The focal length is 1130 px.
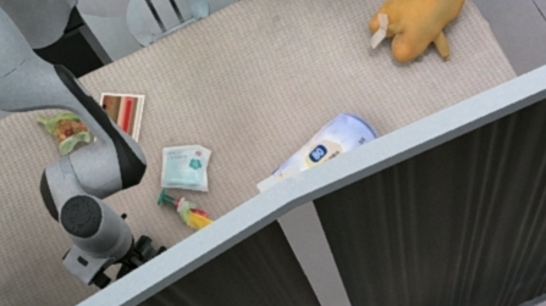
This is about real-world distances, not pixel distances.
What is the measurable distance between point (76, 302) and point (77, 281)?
4.4cm

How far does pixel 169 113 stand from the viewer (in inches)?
92.76

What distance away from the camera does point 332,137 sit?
221.3 centimetres

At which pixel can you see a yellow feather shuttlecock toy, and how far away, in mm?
(191, 217), 2271 mm

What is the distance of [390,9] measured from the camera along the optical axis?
2.293 m

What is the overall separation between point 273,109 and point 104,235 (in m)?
0.564

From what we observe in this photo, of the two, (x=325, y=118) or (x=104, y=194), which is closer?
(x=104, y=194)

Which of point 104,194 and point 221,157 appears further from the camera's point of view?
point 221,157

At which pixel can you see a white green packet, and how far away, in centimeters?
(183, 174), 229.6 centimeters

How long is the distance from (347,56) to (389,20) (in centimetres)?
11.8

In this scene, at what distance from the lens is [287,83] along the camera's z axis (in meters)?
2.344

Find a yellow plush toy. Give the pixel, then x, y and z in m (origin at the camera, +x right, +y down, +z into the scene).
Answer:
[429,15], at (0.316, -0.279, 2.269)

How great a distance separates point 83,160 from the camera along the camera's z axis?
193.8 cm

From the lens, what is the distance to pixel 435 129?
116.5cm

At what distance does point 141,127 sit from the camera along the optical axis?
2.355m

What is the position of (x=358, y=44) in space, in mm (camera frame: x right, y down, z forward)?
(178, -227, 2350)

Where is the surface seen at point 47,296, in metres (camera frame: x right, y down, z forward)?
(-0.449, 0.287, 2.270)

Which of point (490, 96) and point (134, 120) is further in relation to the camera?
point (134, 120)

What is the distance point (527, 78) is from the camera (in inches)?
46.03

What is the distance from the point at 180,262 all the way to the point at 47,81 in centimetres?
76.5
